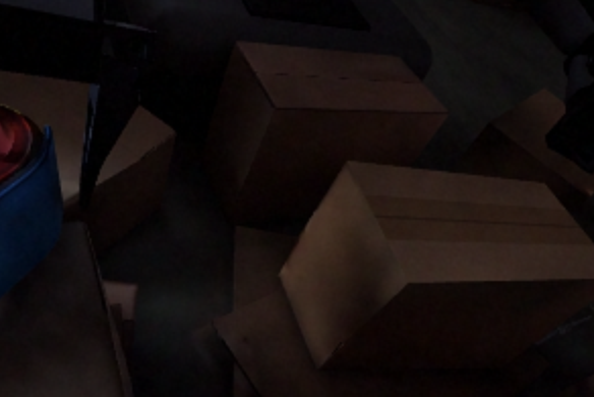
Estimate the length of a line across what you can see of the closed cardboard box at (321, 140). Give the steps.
True size ≈ 29.1 cm
Endpoints: (209, 129), (422, 150)
Size in the image = √((422 - 209)² + (150 - 129)²) = 214 px
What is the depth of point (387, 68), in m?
0.691
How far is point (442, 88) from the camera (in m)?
1.149
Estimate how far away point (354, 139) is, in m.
0.635
